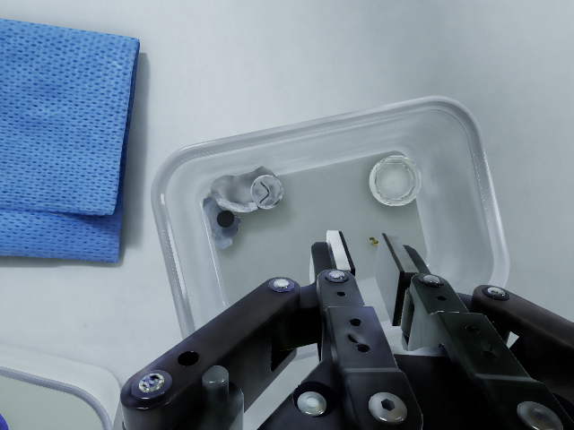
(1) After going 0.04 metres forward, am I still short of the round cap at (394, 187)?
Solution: Yep.
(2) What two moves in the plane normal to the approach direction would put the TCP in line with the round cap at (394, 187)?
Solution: Right: 0.037 metres; up: 0.005 metres.
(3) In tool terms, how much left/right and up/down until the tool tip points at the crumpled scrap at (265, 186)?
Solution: Left: 0.045 metres; up: 0.011 metres.
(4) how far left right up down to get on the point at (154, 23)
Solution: Left: 0.115 metres; up: 0.103 metres.
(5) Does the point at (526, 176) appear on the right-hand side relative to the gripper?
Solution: Yep.
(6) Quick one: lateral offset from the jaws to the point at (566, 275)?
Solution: Right: 0.161 metres.
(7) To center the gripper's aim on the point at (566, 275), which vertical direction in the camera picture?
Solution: Down.
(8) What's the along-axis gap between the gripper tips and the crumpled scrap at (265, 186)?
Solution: ~0.067 metres.
